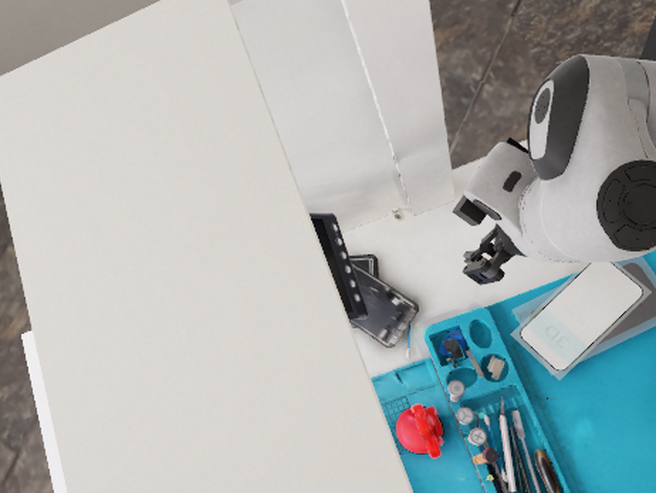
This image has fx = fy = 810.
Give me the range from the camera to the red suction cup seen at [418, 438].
The depth is 102.9 cm.
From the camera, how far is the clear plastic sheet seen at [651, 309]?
103.4 cm, roughly.
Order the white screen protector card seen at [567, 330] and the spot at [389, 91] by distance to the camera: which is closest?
The nearer one is the spot at [389, 91].
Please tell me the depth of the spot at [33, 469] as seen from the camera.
It's about 197.3 cm away.
